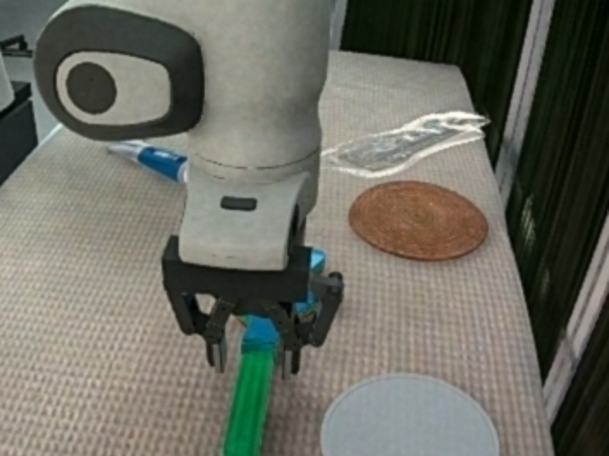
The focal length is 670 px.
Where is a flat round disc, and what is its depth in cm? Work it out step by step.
Pixel: (396, 417)
Edge pixels: (321, 445), (498, 445)
Size in the image = 498 - 321 = 177 px
Real size ≈ 14.5 cm
Distance from the camera = focal length · real size / size in the image = 670 · 14.5 / 177 = 54.9 cm
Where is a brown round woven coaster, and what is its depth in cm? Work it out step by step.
Pixel: (375, 217)
Edge pixels: (347, 221), (486, 221)
Size in the image = 486 - 347 = 139 px
Real size ≈ 16.7 cm
Distance from the camera = focal length · real size / size in the image = 670 · 16.7 / 139 = 80.5 cm
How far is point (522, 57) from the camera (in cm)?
119.6
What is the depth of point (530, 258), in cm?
114.9
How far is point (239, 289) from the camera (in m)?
0.398
